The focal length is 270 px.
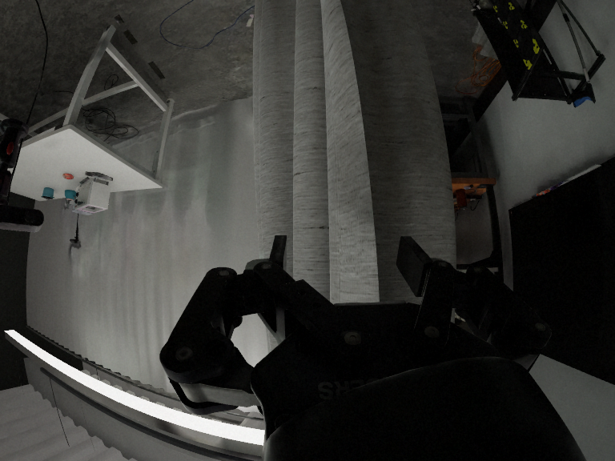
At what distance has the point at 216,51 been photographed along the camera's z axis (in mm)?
1428

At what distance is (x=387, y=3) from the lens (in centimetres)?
29.7

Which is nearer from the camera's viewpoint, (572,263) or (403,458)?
(403,458)

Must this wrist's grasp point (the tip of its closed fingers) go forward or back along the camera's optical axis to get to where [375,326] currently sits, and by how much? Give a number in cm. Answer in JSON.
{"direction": "back", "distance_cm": 8.7}

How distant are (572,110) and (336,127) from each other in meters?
1.44

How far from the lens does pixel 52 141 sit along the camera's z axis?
907mm

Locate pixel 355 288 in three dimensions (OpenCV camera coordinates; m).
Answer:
(0.034, 0.041, 0.186)

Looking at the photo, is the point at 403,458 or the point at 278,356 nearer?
the point at 403,458

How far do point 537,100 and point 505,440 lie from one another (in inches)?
70.84

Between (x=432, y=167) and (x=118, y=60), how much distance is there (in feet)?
6.13

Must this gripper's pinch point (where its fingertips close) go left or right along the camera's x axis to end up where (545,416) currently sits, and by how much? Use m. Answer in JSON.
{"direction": "right", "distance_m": 0.018}

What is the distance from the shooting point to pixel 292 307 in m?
0.09

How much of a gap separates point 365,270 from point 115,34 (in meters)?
1.95

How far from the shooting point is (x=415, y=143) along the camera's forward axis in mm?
271

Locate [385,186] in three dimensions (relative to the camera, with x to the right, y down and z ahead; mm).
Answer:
(81, -46, 273)

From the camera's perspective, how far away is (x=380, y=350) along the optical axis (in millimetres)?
77

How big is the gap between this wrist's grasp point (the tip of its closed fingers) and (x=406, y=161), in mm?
154

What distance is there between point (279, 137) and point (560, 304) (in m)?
1.52

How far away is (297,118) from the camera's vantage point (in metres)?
0.28

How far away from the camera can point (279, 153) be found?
36.7 cm

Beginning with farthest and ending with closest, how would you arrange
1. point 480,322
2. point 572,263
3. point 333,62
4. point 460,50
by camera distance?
point 460,50
point 572,263
point 333,62
point 480,322

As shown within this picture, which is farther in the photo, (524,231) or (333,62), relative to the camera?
(524,231)

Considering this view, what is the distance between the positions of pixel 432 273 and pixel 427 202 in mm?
168

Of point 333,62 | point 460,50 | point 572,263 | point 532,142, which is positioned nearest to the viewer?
point 333,62

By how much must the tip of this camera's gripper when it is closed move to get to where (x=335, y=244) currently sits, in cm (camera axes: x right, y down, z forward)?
(0.0, 0.1, 3.6)

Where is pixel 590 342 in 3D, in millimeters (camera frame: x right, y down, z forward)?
(1238, 488, 645)

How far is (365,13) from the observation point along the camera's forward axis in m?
0.30
